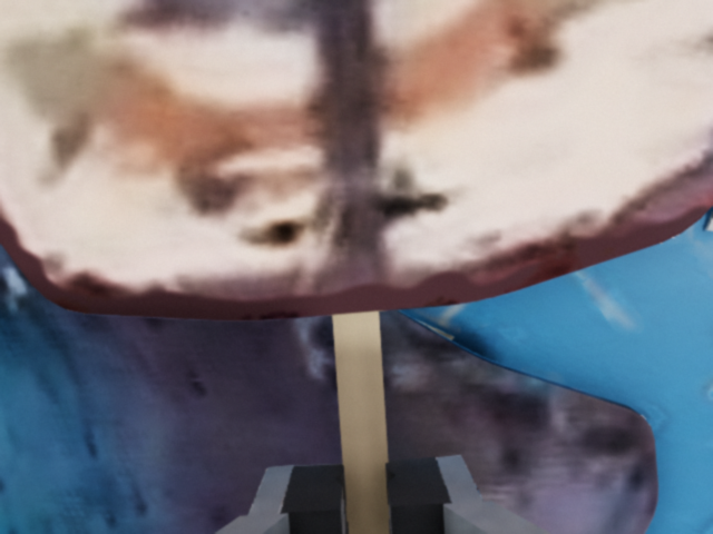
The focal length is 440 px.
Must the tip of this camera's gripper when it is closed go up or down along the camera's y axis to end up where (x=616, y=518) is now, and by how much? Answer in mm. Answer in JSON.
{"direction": "down", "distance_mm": 18}

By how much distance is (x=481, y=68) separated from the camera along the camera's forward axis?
0.242ft

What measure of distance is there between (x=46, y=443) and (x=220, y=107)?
9.6 centimetres

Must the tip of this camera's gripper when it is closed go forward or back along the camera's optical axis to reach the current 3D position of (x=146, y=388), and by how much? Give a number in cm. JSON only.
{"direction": "forward", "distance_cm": 2.1}

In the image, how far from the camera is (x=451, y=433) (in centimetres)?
10.9

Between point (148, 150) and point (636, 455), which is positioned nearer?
point (148, 150)

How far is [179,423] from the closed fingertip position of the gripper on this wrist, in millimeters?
51

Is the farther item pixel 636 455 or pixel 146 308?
pixel 636 455

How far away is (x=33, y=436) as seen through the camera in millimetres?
110

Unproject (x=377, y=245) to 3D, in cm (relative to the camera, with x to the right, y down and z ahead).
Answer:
(0.4, -0.4, 7.6)

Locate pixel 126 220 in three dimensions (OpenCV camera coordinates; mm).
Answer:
(-40, -8, 76)

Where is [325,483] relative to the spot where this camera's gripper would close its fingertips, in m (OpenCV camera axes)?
(-0.007, -0.008, -0.012)

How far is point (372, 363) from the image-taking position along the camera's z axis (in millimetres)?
80

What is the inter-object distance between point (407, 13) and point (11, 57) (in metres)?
0.07

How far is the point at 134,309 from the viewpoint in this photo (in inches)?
3.04

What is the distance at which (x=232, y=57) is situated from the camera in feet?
0.24

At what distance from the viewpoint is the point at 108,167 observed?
7.5 centimetres

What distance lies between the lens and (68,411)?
109 millimetres

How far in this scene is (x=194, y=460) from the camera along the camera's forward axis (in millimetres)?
110

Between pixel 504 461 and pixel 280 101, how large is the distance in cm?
9.7

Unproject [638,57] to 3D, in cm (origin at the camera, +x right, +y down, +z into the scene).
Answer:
(4.7, -3.5, 7.4)

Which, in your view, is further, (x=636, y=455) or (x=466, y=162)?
(x=636, y=455)

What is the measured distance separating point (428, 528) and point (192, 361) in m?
0.07

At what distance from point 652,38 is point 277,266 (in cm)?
7.3

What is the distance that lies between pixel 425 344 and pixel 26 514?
0.11 metres
